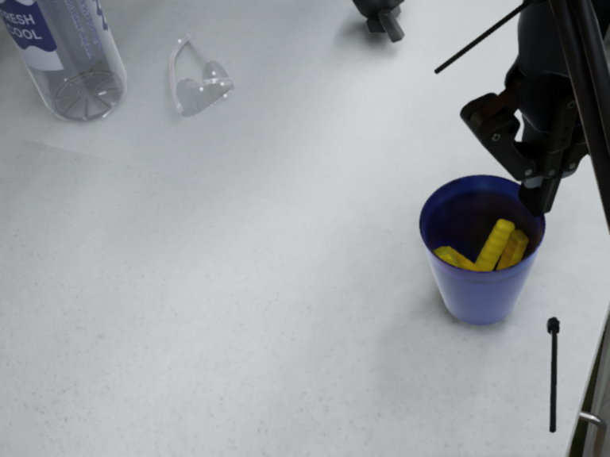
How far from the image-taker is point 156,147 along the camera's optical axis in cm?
81.3

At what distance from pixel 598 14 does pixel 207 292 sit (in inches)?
14.18

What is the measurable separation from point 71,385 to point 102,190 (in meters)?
0.181

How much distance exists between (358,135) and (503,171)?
12.3 centimetres

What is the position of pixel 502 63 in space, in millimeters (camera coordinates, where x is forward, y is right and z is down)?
(814, 167, -140)

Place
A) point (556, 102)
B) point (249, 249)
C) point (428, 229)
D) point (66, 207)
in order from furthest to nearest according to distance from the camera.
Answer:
point (66, 207), point (249, 249), point (428, 229), point (556, 102)

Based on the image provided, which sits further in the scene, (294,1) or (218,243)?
(294,1)

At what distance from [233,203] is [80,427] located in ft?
0.694

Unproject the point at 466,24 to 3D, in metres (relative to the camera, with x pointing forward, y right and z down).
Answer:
(0.851, 0.143, -0.181)

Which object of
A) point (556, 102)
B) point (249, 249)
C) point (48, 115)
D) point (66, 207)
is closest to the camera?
point (556, 102)

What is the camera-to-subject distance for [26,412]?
0.670m

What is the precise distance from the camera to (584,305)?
25.89 inches

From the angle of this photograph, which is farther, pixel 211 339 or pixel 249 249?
pixel 249 249

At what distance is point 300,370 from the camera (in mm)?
659

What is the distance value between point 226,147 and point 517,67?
33.5 cm

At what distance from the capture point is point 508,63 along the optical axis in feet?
2.669

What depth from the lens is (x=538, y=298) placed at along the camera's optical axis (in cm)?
66.6

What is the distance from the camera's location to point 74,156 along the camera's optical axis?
821mm

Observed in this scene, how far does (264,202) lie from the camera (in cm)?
75.7

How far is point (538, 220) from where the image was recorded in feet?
2.003

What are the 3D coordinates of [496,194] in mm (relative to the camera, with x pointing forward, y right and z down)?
(635, 126, -22)

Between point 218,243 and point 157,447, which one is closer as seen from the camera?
point 157,447

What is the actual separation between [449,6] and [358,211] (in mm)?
246
